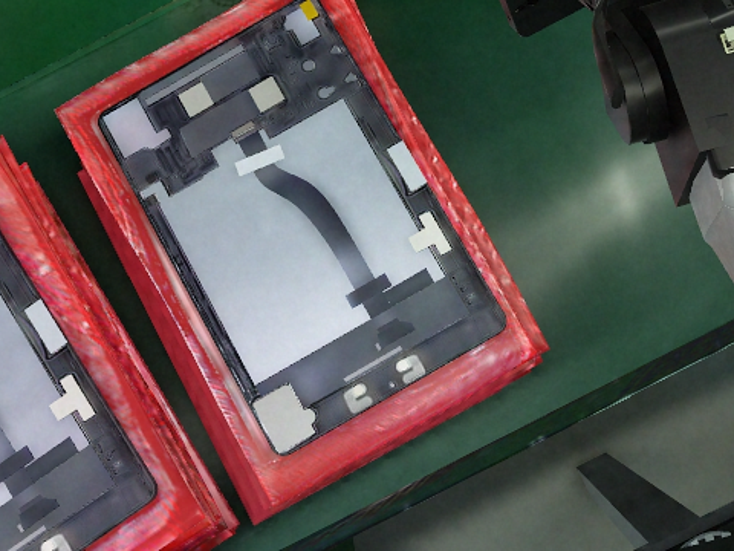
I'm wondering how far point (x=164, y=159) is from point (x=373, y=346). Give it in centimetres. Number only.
18.1
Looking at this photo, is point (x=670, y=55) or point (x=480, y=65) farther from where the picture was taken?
point (x=480, y=65)
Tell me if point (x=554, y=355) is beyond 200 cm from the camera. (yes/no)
no
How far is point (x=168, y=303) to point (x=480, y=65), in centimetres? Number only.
27.8
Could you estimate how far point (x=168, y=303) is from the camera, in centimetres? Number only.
70.9
